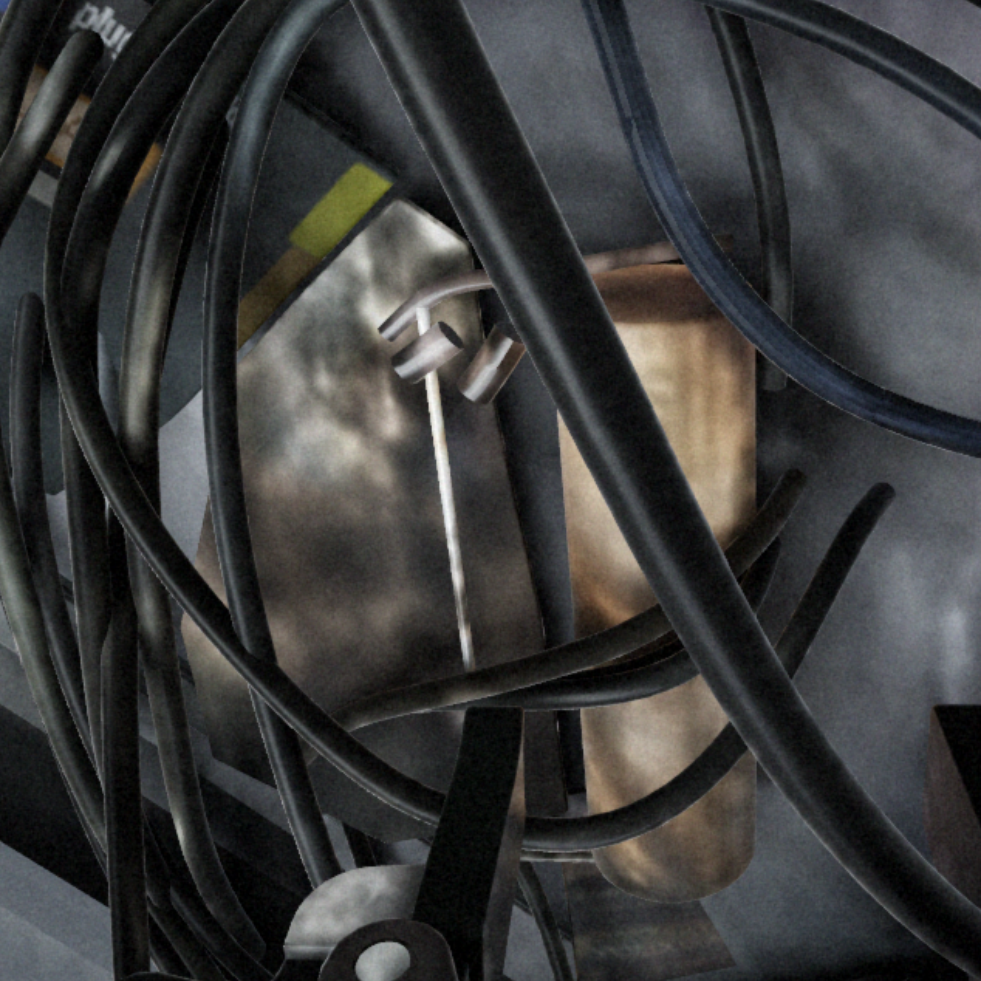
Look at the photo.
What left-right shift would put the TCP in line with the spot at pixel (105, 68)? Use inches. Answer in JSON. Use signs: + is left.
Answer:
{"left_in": 3.7}
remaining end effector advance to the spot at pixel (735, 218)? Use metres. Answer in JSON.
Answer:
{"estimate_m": 0.075}
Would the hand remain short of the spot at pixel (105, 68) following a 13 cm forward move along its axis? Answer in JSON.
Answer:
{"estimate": false}
